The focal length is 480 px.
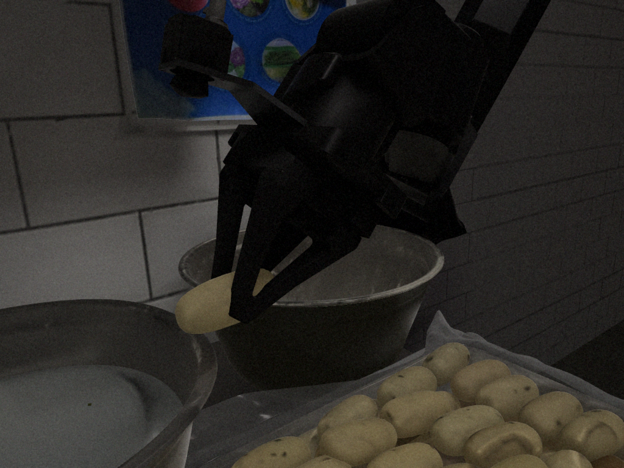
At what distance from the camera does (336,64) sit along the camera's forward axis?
26.0 centimetres

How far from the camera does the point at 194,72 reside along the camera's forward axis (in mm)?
224

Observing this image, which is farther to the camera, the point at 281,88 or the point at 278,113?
the point at 281,88

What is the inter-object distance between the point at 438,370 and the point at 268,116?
0.271 metres

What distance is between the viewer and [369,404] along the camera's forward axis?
0.363 m

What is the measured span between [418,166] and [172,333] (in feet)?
0.763

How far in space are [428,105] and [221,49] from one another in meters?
0.121

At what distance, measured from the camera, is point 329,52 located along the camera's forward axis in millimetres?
291

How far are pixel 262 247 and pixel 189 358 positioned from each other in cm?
11.6

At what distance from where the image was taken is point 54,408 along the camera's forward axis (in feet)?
1.050

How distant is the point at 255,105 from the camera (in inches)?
10.03

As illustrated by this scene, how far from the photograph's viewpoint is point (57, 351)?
1.241 ft

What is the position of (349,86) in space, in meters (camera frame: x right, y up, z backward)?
(0.020, 0.080, -0.261)

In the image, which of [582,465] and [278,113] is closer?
[278,113]

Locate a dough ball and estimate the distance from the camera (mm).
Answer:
(204, 301), 246 mm

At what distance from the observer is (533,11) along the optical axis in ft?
1.733

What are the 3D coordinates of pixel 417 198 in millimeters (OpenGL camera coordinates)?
(112, 37, -511)

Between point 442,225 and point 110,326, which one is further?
point 442,225
